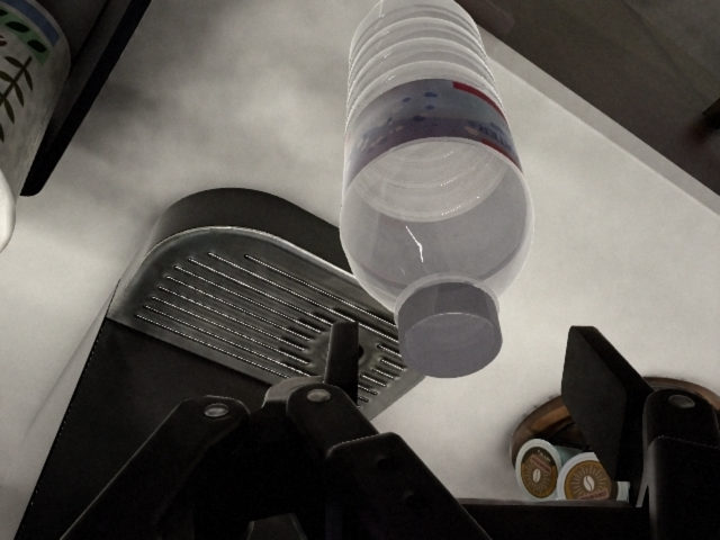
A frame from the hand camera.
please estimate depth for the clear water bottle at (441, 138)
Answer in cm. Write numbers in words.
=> Nineteen centimetres.
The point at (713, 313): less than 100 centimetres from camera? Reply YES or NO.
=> YES.
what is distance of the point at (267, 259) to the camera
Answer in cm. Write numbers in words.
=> Thirty-six centimetres.
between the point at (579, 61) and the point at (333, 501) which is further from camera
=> The point at (579, 61).
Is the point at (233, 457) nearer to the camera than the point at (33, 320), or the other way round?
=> The point at (233, 457).
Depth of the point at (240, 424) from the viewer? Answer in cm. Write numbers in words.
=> Eleven centimetres.
